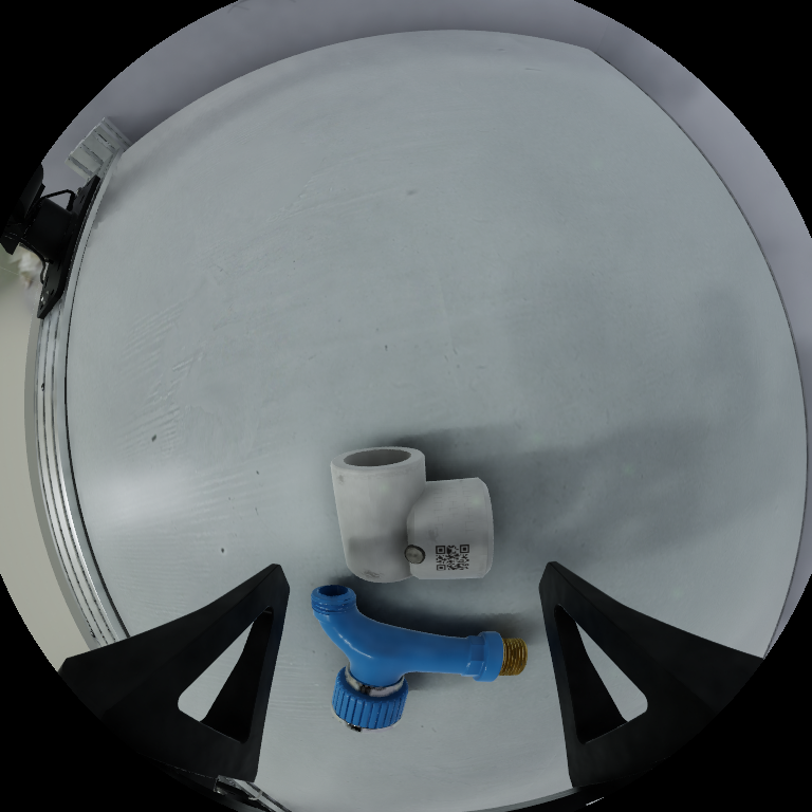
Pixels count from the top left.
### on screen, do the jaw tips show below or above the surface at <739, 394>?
Below.

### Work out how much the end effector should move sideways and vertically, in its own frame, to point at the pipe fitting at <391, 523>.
0.3 inches to the left; 0.6 inches up.

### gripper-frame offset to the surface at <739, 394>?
9.3 inches to the right; 2.0 inches up; 2.4 inches forward.

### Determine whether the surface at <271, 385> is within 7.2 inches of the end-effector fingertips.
Yes.

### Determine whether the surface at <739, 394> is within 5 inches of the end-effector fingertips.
No.

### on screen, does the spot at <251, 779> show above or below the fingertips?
Below.

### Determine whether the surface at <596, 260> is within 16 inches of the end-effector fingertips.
Yes.

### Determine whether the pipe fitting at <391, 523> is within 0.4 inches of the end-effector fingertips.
No.

